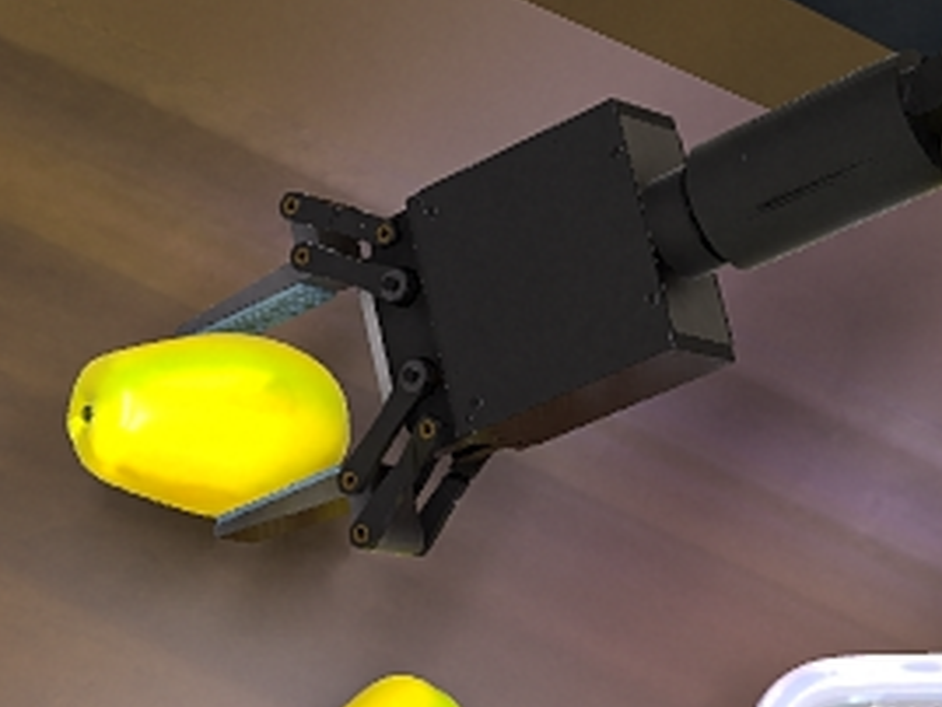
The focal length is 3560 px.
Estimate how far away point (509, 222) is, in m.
1.241
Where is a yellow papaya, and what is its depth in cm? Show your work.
Position in the image: (257, 421)
Edge pixels: (73, 447), (345, 402)
Size in the image = √((345 - 73)² + (447 - 402)²) = 276 px
Actual size ≈ 10.5 cm
Distance from the camera = focal length · actual size / size in the image = 3560 · 10.5 / 276 = 135.4 cm
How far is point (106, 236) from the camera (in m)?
1.480
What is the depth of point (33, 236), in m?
1.480
